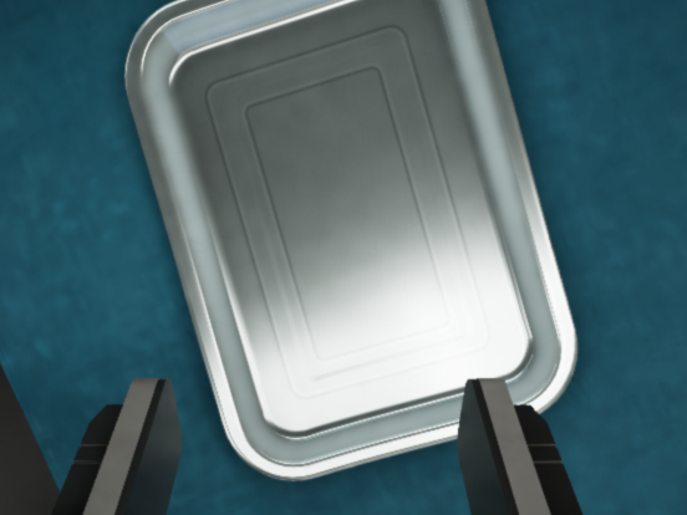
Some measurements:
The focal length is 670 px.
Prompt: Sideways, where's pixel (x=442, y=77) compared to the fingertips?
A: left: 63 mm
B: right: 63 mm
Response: B

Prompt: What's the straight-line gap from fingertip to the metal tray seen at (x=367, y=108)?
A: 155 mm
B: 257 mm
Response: B

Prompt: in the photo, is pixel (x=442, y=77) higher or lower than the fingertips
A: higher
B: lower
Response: A

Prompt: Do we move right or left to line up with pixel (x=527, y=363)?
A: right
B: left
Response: A

